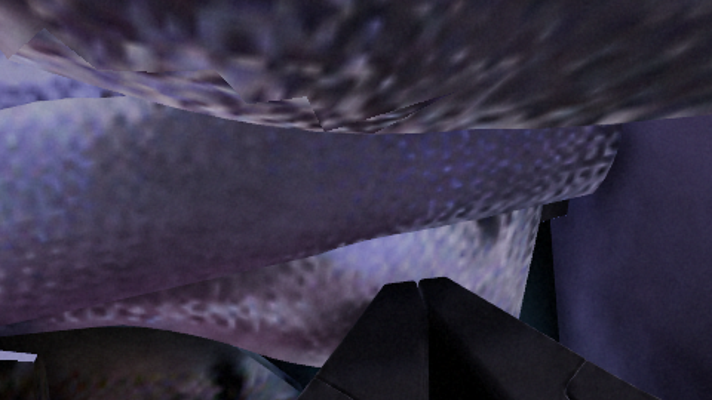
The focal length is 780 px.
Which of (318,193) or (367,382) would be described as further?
(318,193)

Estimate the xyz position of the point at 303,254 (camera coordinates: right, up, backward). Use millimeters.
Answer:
(-7, -7, -101)

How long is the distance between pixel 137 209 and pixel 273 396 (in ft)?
0.14

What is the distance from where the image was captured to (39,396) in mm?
98

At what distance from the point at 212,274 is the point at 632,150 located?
0.182 ft

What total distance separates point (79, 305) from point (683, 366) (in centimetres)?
7.1

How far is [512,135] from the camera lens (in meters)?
0.10

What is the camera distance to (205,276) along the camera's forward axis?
0.10 metres

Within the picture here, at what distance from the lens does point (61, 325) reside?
0.339 feet

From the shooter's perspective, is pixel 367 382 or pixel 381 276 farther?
pixel 381 276

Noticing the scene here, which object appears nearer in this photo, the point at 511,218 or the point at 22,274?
the point at 22,274

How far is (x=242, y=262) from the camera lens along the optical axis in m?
0.10

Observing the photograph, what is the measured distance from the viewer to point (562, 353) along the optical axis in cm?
7.8

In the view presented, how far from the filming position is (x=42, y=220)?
0.281 ft

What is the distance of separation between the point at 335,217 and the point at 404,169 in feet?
0.03

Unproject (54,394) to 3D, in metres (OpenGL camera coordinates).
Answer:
(-0.041, -0.027, -0.108)

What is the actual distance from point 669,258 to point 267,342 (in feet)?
0.17

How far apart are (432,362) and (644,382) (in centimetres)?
2.8

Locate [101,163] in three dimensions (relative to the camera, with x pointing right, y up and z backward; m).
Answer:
(-0.028, 0.004, -0.087)

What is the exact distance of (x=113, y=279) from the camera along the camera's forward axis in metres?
0.09

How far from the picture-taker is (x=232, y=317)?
105 mm
